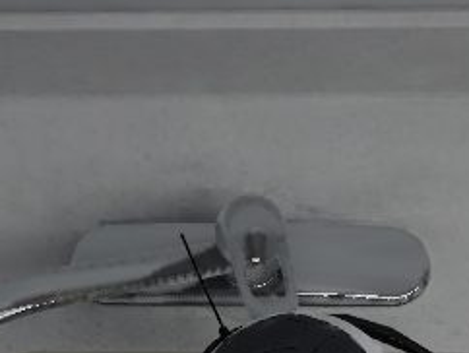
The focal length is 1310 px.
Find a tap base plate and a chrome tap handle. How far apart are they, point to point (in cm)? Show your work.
Tap base plate: at (355, 256), depth ≈ 93.0 cm
Chrome tap handle: at (243, 222), depth ≈ 84.4 cm
Gap in the image plane ≈ 8.3 cm
Depth gap = 93.0 - 84.4 = 8.6 cm
Total distance = √(gap in the image plane² + depth gap²) = √(8.3² + 8.6²) = 12.0 cm
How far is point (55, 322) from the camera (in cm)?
93.6
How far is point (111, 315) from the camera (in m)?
0.937
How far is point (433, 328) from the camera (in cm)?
92.4
